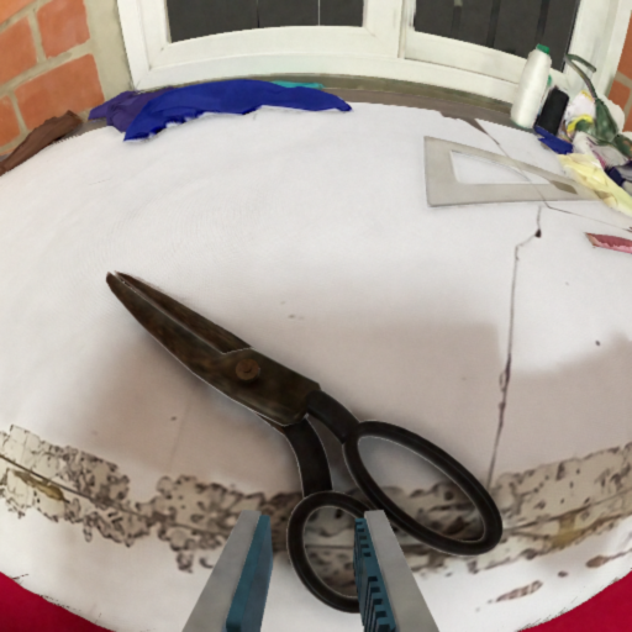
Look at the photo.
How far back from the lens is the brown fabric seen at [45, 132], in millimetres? 454
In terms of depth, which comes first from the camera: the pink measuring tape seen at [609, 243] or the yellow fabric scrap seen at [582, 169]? pink measuring tape
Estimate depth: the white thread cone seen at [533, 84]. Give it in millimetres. 363
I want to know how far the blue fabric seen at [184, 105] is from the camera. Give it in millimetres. 376
